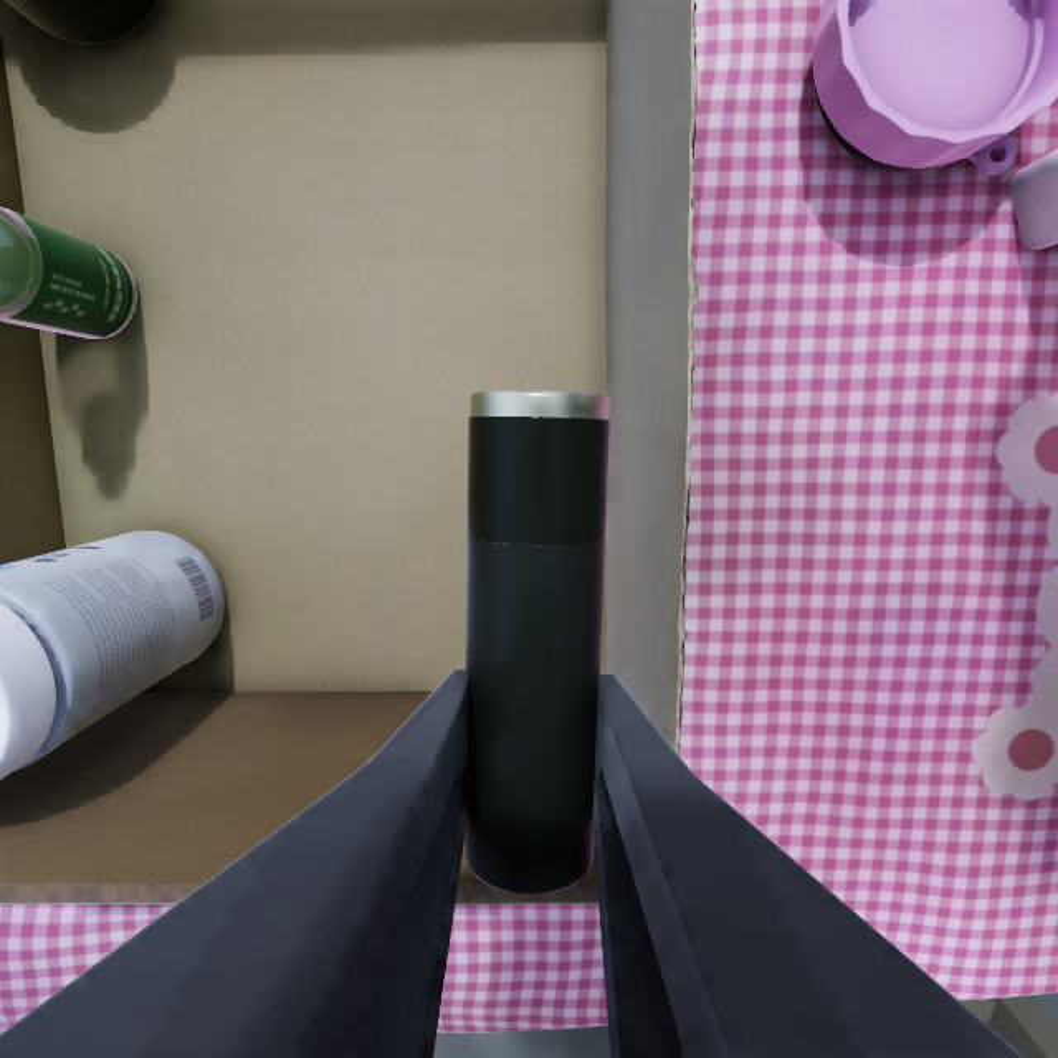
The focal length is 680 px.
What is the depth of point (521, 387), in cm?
23.3
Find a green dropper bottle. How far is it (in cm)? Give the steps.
Location: (90, 291)
Edges: (52, 332), (72, 234)
Size in the image = √((72 - 52)² + (332 - 234)²) = 100 px
True size ≈ 3.0 cm
Depth = focal length · true size / size in the image = 680 · 3.0 / 100 = 20.4 cm
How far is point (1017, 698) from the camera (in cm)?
24.5
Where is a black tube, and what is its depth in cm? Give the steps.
Location: (551, 473)
Edges: (538, 390), (538, 545)
Size in the image = 545 - 390 = 155 px
True size ≈ 2.1 cm
Depth = focal length · true size / size in the image = 680 · 2.1 / 155 = 9.2 cm
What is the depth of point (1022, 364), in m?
0.23
